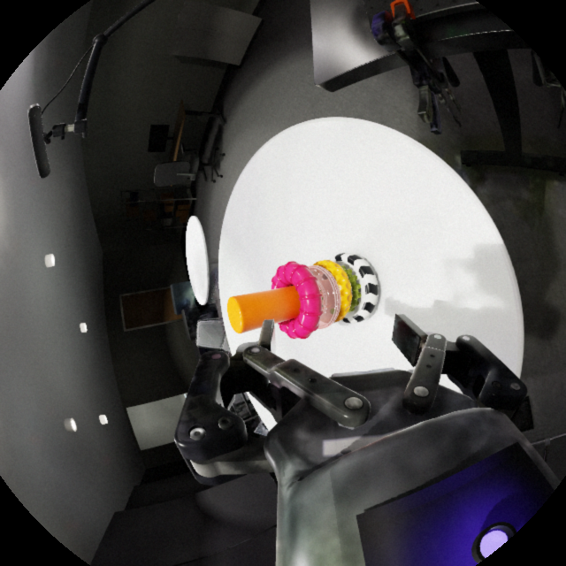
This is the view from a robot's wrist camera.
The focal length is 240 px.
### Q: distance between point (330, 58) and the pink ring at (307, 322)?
About 0.435m apart.

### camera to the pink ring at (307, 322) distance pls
The camera is 0.254m from the pink ring at (307, 322).

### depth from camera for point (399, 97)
Depth: 1.048m.

